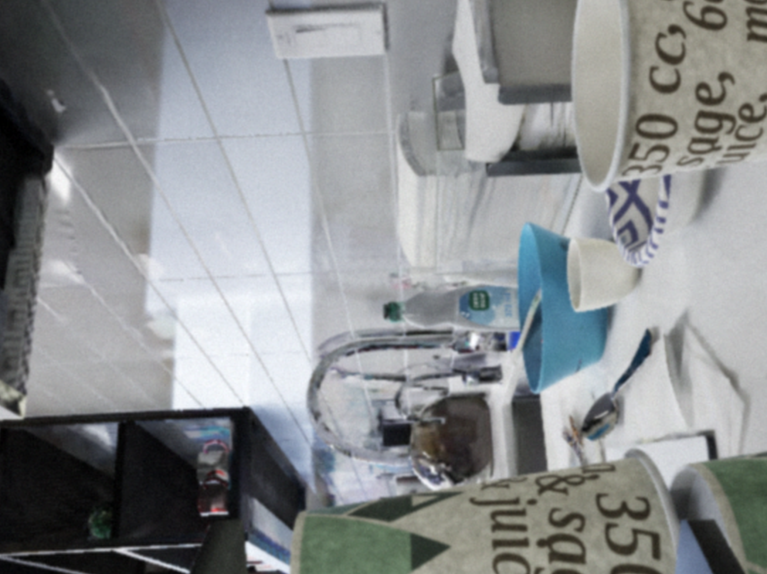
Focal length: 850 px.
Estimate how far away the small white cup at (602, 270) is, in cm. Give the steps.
True span ≈ 5.6 cm
Endpoints: (602, 239), (602, 307)
Span in pixels = 307 − 239 = 68 px
Depth = focal length × true span / span in pixels = 850 × 5.6 / 68 = 70.0 cm
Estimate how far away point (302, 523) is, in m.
0.267
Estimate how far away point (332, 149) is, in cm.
106.3
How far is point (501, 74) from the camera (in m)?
0.659
